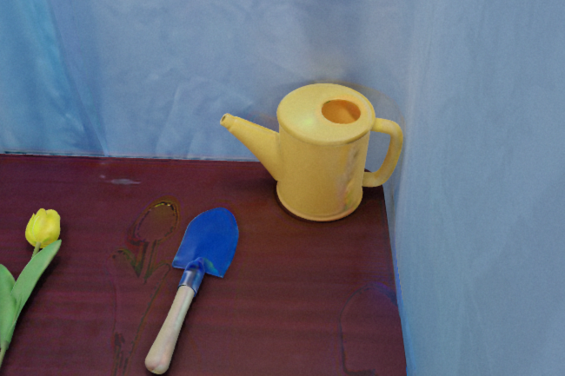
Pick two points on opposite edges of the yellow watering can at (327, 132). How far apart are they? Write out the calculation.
Actual size ~ 13.3 cm
Opposite edges: (272, 176), (369, 100)
Size in the image = sqrt((369 - 272)**2 + (176 - 100)**2) = 123 px
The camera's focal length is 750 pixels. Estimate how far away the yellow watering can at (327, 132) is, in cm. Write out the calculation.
Distance from the camera = focal length * actual size / size in the image = 750 * 13.3 / 123 = 81.1 cm
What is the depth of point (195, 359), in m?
0.691
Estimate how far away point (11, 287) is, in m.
0.741
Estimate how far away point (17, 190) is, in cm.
86.3
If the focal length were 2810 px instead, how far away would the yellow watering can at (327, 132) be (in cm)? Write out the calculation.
Distance from the camera = focal length * actual size / size in the image = 2810 * 13.3 / 123 = 303.8 cm
